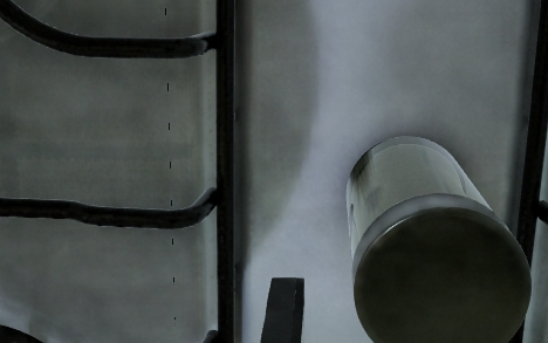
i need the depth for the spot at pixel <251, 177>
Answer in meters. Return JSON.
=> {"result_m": 0.274}
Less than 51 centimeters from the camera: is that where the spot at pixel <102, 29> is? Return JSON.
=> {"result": true}
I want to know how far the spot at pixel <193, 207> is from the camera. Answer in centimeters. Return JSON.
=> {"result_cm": 25.6}
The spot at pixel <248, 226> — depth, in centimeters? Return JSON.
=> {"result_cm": 27.9}
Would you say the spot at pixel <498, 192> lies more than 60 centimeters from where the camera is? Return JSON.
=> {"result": false}
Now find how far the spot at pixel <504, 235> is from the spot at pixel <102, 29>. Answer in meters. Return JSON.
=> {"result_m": 0.179}
